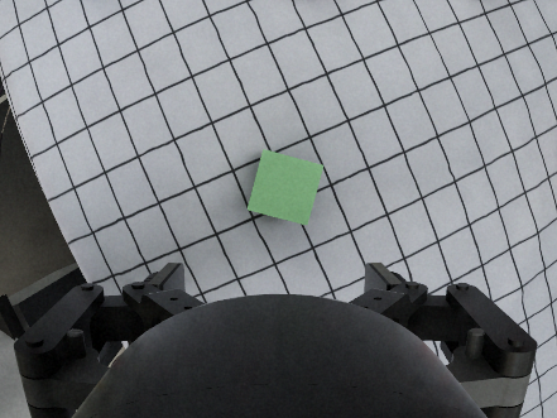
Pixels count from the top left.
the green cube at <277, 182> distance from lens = 0.315 m
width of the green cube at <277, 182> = 0.049 m
